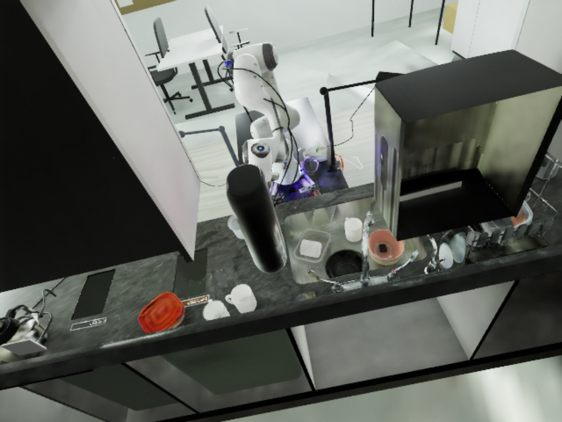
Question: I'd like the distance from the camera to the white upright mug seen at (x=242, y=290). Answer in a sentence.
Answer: The camera is separated from the white upright mug seen at (x=242, y=290) by 47.4 in.

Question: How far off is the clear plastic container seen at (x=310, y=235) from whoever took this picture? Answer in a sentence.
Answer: Measured from the camera, the clear plastic container seen at (x=310, y=235) is 60.9 in away.

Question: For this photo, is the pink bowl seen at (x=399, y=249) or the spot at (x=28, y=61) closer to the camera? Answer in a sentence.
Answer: When the pink bowl seen at (x=399, y=249) and the spot at (x=28, y=61) are compared by distance to the camera, the closer is the spot at (x=28, y=61).

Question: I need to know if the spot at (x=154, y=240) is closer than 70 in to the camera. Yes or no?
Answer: yes

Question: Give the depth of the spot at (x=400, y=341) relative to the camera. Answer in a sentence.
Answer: From where the picture was taken, the spot at (x=400, y=341) is about 68.3 in away.

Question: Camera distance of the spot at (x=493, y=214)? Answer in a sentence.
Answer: The distance between the camera and the spot at (x=493, y=214) comes out to 34.8 in.

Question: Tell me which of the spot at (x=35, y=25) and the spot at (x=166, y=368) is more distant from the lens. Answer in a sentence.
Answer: Between the spot at (x=166, y=368) and the spot at (x=35, y=25), the one that lies farther from the camera is the spot at (x=166, y=368).

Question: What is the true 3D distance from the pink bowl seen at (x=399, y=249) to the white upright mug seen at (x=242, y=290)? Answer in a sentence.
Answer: Measured in 3D, the distance from the pink bowl seen at (x=399, y=249) to the white upright mug seen at (x=242, y=290) is 26.9 in.

